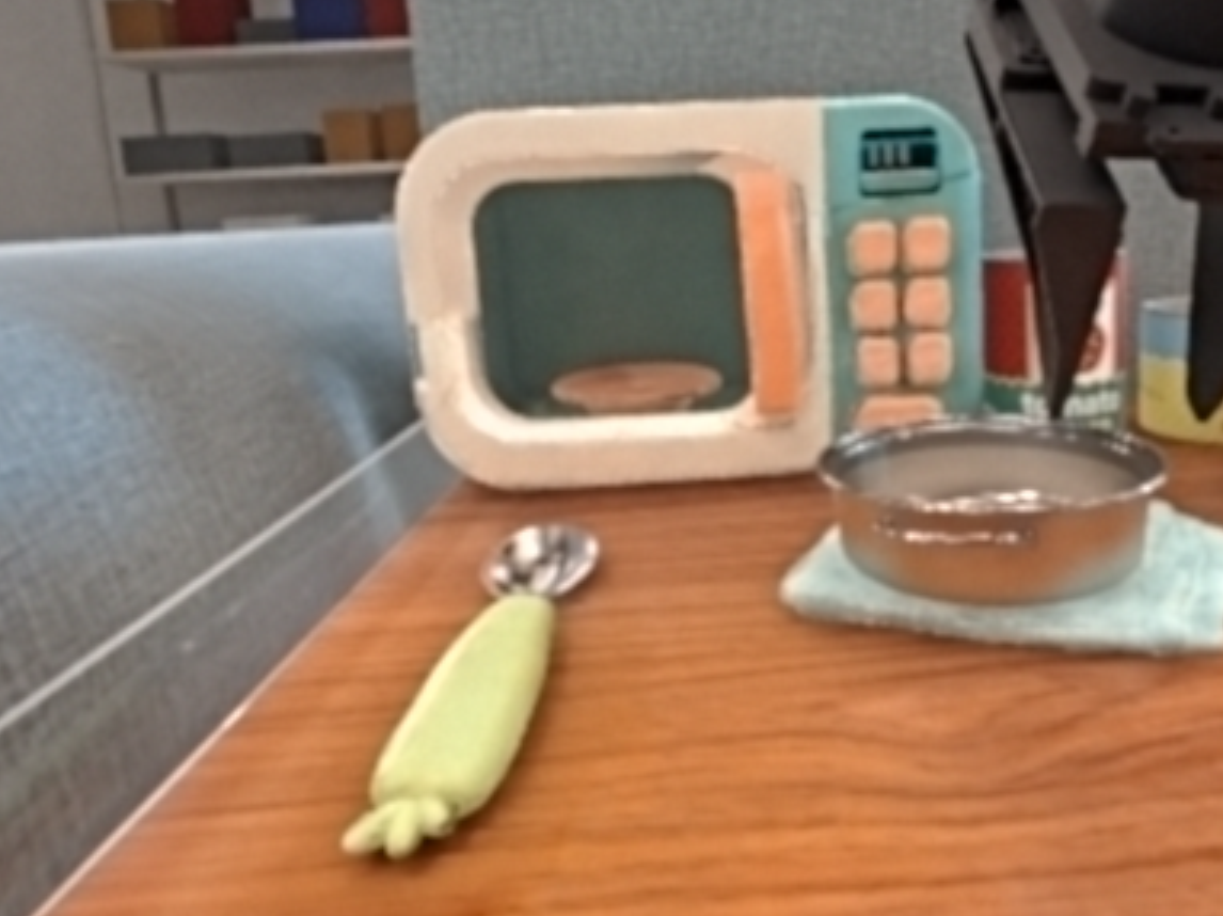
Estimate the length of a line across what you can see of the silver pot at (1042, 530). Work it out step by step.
Physical span ≈ 8.3 cm
Edge pixels: (835, 512), (1148, 512)
Span in pixels = 1148 - 835 = 313 px
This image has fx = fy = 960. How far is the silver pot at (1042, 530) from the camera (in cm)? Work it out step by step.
Distance from the camera = focal length × physical span / span in pixels = 960 × 8.3 / 313 = 25.5 cm
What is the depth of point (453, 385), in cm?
38.0
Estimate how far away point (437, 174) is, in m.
0.367
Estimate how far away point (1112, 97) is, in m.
0.223
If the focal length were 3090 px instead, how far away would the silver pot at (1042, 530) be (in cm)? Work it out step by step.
Distance from the camera = focal length × physical span / span in pixels = 3090 × 8.3 / 313 = 81.9 cm
